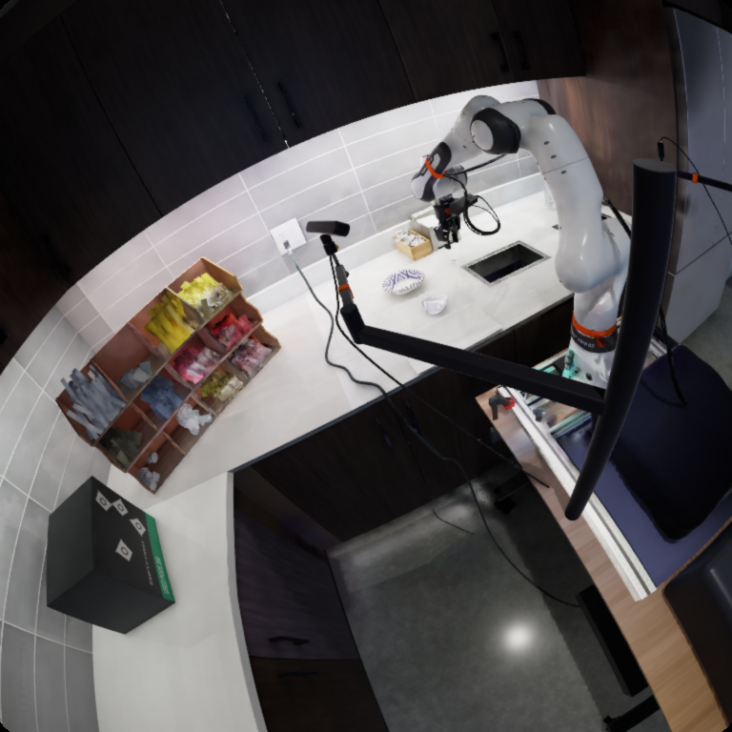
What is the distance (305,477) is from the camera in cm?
105.5

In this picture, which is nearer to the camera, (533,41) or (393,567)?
(533,41)

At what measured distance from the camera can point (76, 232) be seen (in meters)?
0.754

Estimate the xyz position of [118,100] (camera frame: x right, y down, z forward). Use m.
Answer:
(-0.673, -0.722, 0.593)

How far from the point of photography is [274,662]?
2.018 feet

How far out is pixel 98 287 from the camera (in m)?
1.152

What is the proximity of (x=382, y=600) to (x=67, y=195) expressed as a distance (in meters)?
1.861

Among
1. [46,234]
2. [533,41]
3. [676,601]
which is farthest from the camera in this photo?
[533,41]

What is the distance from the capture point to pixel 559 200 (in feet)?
1.832

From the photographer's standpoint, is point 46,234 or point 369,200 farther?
point 369,200

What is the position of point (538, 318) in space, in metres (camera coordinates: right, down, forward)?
(0.522, -0.142, 0.969)

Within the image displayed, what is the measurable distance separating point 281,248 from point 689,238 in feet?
5.746

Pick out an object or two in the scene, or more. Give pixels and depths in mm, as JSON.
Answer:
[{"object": "cupboard door", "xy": [373, 492], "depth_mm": 1228}, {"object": "black carton", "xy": [111, 547], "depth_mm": 584}, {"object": "wall cabinet door", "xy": [537, 38], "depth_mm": 768}]

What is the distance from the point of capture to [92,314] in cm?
120.2

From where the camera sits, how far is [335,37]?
681mm

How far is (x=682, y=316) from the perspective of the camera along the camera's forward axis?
4.282 feet

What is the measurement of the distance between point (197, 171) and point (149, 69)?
357mm

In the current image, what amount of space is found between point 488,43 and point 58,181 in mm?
1410
